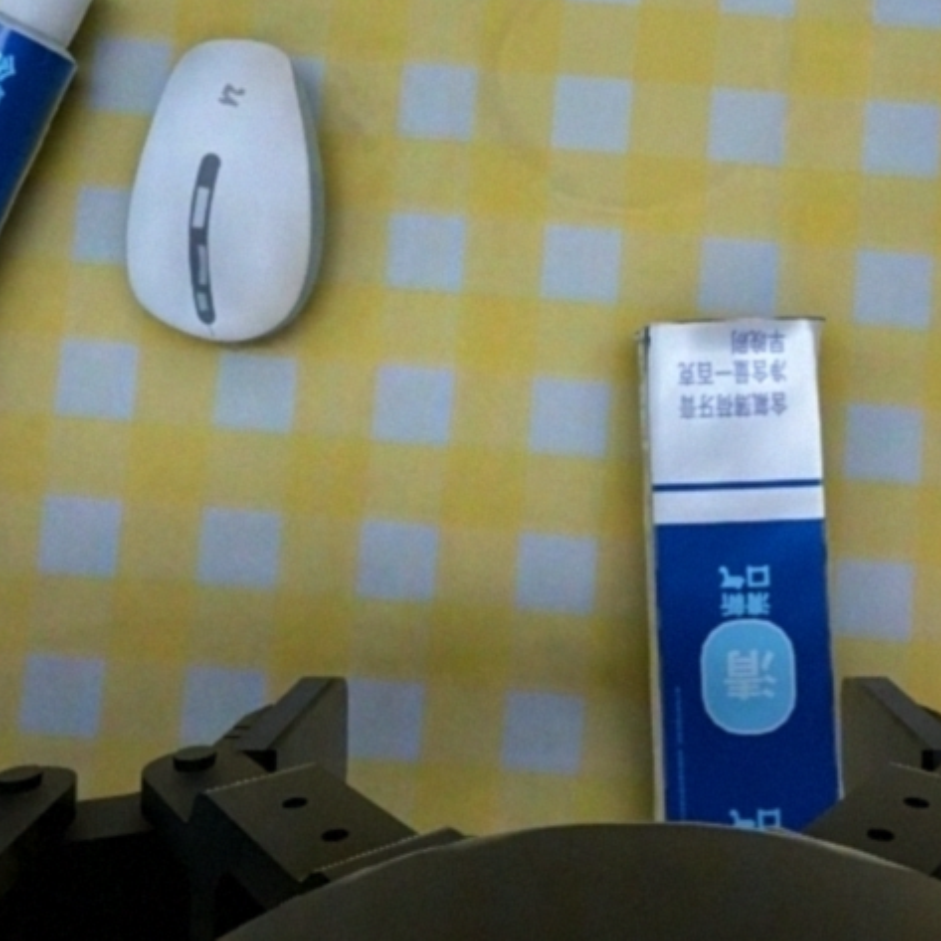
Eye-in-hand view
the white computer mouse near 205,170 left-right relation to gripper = Left.
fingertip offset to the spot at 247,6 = Left by 12 centimeters, up by 20 centimeters, forward by 15 centimeters.
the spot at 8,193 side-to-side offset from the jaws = Left by 19 centimeters.
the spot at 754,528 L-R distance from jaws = Right by 5 centimeters.
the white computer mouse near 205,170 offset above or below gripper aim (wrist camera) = Up by 13 centimeters.
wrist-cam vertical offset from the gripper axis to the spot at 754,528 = Up by 2 centimeters.
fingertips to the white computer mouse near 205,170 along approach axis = 12 centimeters.
